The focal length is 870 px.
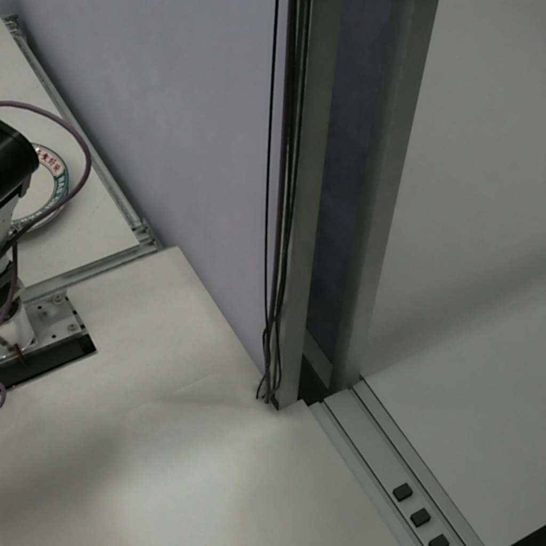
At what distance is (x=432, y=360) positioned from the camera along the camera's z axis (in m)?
1.281

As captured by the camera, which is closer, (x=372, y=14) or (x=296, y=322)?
(x=372, y=14)

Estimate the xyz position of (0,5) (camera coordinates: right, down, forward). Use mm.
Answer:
(-561, -551, 1781)

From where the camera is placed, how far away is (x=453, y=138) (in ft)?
5.230

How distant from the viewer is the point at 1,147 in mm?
935

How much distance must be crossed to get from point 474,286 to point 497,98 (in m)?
0.479

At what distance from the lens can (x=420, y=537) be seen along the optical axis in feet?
3.646

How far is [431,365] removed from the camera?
1275mm

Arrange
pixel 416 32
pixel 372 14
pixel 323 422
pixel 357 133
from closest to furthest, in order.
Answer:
pixel 416 32 < pixel 372 14 < pixel 357 133 < pixel 323 422

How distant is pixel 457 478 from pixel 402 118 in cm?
53.8

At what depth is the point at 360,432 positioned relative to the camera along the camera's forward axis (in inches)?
47.38

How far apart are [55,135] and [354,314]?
0.737m

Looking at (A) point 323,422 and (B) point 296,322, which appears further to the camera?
(A) point 323,422

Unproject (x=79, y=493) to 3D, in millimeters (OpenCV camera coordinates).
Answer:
(-251, 286, 1123)

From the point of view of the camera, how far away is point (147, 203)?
1.465 meters

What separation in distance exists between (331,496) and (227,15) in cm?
62.2

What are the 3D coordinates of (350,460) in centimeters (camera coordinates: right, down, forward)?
(10.5, 25.5, 117.6)

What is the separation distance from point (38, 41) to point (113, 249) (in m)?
0.620

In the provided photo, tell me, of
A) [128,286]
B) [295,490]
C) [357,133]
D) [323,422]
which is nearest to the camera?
[357,133]

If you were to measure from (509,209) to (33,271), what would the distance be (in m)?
0.798

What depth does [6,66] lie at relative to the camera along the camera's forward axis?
167.7cm

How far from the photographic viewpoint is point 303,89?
2.470 ft

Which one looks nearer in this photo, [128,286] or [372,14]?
[372,14]
